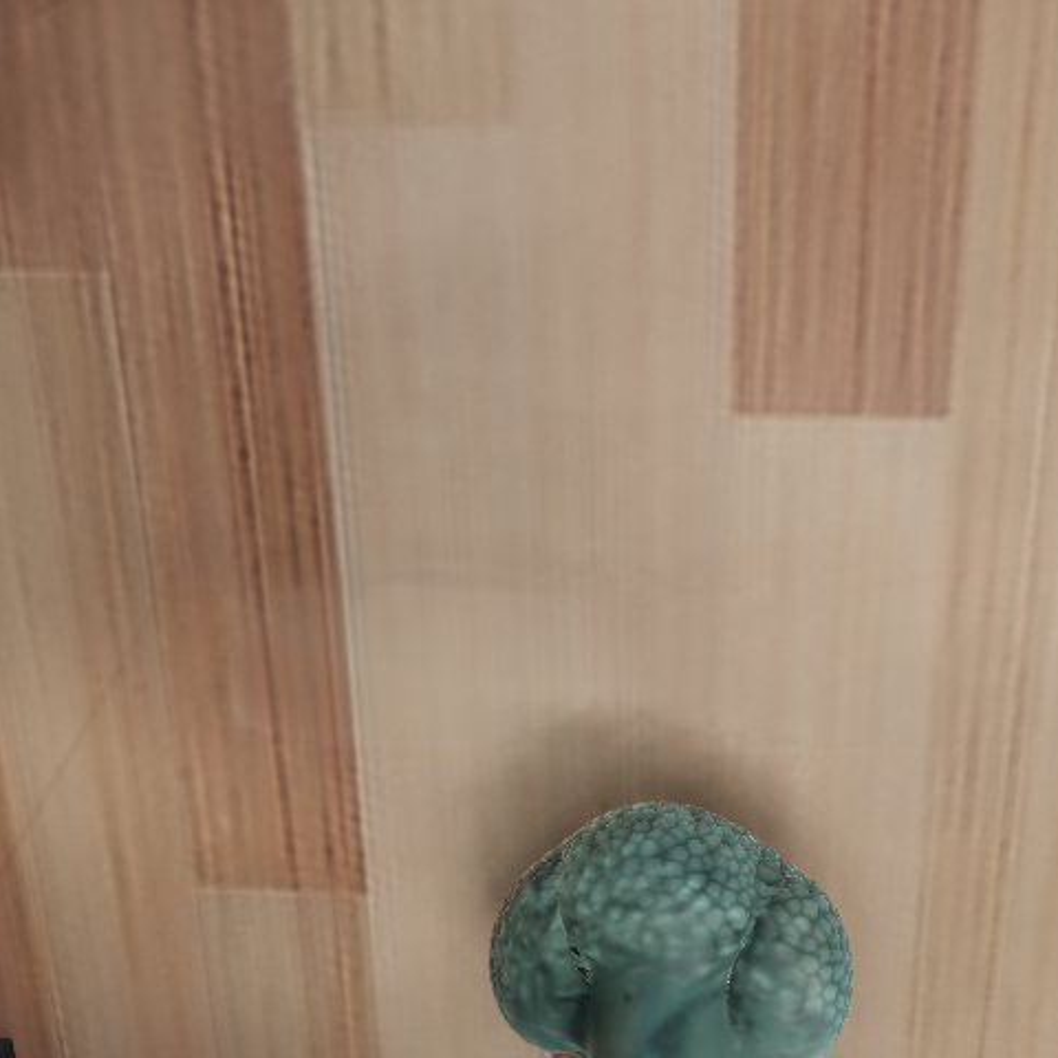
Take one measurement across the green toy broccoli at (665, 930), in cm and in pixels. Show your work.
Actual size ≈ 5.1 cm
Edges: (491, 930), (846, 930)
Apparent size = 846 − 491 = 355 px
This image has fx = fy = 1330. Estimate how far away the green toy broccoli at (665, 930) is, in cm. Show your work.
Depth = focal length × actual size ÷ apparent size = 1330 × 5.1 ÷ 355 = 19.1 cm
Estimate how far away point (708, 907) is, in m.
0.183
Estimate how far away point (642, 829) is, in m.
0.192
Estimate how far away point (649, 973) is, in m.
0.181
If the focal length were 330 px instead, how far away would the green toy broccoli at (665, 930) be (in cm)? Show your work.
Depth = focal length × actual size ÷ apparent size = 330 × 5.1 ÷ 355 = 4.7 cm
